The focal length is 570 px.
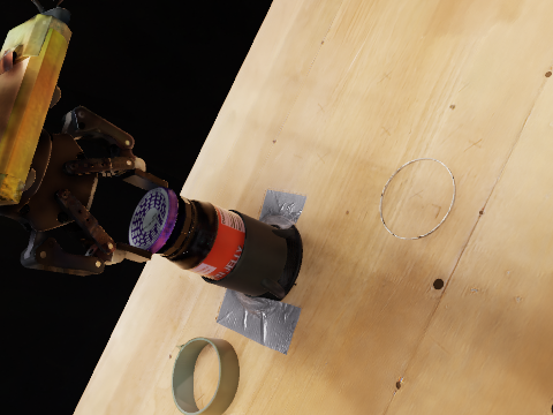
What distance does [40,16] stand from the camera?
39.5 cm

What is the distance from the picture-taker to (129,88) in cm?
102.0

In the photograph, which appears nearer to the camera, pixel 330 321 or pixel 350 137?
pixel 330 321

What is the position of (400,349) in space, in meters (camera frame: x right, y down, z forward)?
(0.105, 0.121, 0.483)

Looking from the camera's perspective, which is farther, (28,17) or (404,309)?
(28,17)

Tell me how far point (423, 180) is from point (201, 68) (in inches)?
25.81

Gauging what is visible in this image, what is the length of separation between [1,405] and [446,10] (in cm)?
97.6

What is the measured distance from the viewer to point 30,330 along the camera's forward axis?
1.029 m

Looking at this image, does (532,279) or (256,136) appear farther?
(256,136)

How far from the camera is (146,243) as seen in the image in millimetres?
528

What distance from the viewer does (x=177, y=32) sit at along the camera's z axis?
1023 millimetres

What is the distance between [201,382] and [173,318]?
0.107m

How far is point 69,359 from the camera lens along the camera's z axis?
109.7 cm

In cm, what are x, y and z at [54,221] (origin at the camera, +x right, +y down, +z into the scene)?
(-17.8, 1.2, 46.8)

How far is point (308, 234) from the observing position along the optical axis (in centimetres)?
60.9

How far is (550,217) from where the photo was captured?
429 mm

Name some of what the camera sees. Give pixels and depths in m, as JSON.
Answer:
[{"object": "tape roll", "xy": [181, 371], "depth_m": 0.653}]

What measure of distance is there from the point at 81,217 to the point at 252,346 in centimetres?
23.6
